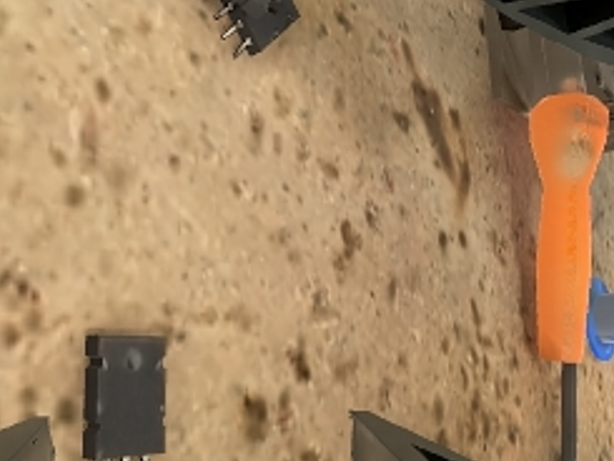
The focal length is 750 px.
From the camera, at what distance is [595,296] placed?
1.341ft

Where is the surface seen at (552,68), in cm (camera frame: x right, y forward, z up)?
(10.3, 34.4, 7.0)

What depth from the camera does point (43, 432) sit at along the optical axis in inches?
2.58

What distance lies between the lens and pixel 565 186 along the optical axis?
33.5 centimetres

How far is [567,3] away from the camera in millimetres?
174

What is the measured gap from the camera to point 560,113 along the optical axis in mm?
332

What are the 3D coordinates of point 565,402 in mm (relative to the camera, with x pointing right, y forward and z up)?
(104, 334, -70)

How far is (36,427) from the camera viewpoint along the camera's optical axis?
0.06 metres

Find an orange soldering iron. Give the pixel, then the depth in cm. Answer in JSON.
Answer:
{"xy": [560, 266], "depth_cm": 33.2}

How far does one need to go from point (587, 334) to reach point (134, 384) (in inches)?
11.49

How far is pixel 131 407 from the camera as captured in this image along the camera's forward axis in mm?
159

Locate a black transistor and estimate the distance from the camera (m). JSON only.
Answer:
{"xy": [114, 374], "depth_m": 0.157}

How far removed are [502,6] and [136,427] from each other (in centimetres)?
11.8

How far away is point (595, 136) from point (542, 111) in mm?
23

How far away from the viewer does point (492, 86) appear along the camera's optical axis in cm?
35.0
